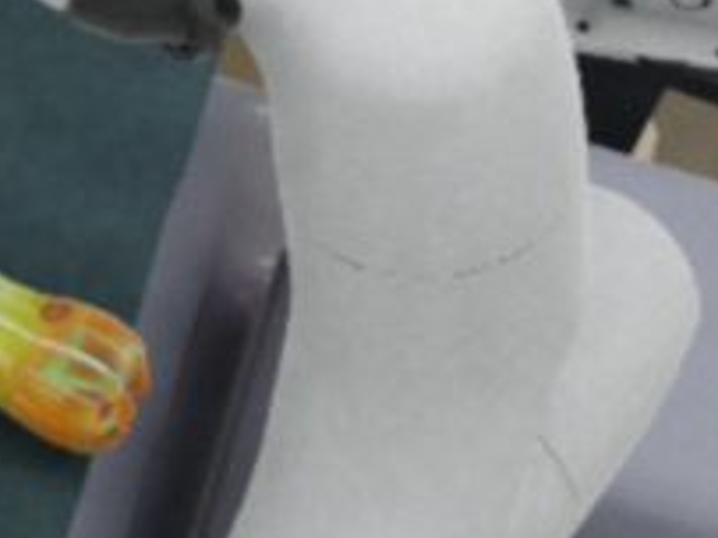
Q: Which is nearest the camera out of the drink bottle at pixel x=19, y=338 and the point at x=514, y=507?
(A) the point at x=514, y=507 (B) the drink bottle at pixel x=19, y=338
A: A
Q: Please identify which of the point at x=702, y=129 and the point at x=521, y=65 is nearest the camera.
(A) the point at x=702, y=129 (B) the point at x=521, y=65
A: B
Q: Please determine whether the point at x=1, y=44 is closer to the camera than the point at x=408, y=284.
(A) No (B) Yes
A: A
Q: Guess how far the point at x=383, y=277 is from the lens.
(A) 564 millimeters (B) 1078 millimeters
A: B
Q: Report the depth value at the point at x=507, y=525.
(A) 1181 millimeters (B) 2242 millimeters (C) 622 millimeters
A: A
